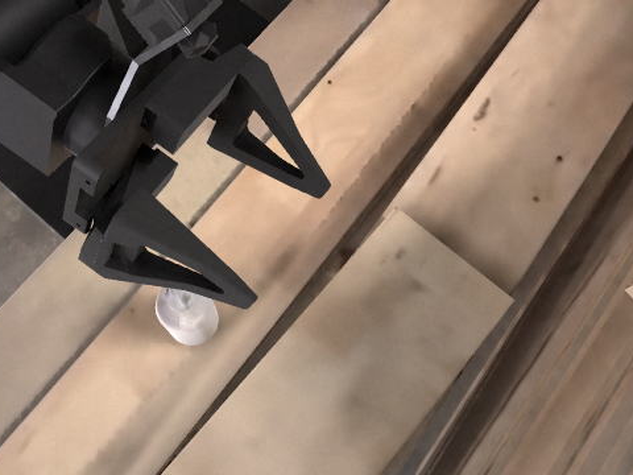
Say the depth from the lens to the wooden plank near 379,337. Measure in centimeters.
approximately 42.2 centimetres
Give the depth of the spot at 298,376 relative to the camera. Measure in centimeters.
approximately 41.2 centimetres
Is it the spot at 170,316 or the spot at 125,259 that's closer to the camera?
the spot at 125,259
